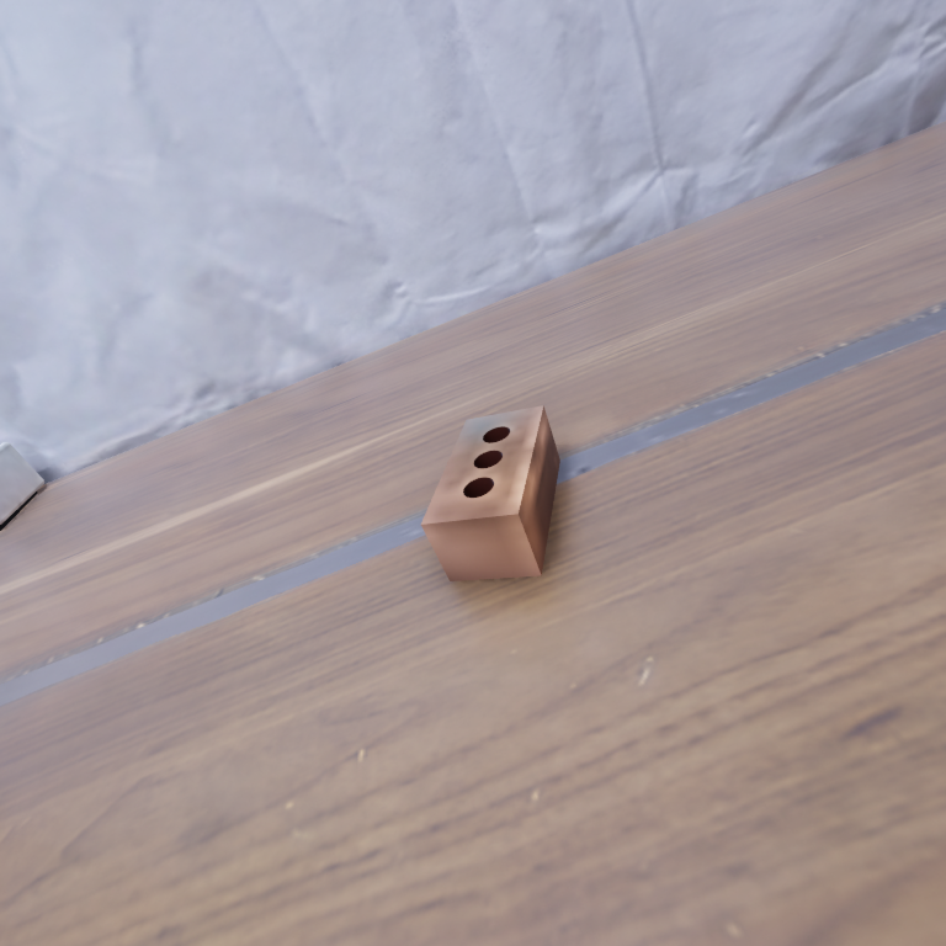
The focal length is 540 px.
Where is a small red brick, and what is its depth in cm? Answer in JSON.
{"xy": [489, 498], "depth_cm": 18.2}
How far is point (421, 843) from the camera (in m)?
0.129
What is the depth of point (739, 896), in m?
0.102
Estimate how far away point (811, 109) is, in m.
0.426
